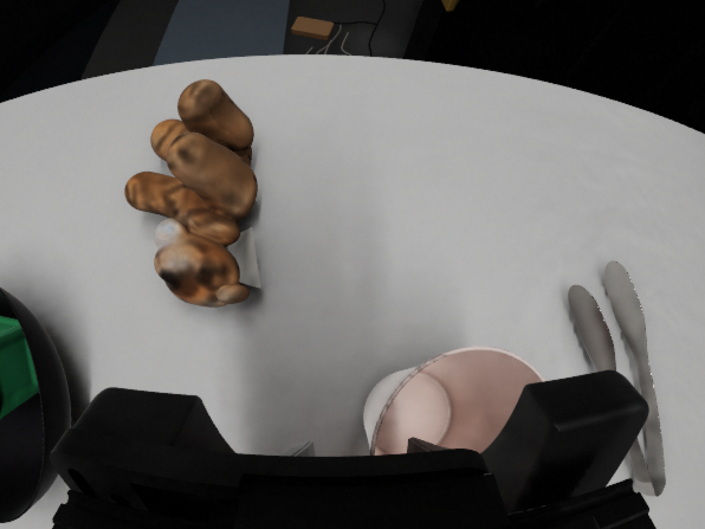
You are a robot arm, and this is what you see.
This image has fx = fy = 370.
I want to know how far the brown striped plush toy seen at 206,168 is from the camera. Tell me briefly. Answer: 7.1 in or so.
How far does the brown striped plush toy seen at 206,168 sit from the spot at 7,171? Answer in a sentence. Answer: I'd say 10.6 in.
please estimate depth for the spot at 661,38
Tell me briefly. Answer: About 22.5 in from the camera.
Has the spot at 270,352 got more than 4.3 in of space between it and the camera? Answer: Yes
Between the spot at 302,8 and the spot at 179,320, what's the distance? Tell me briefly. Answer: Close to 59.2 in.
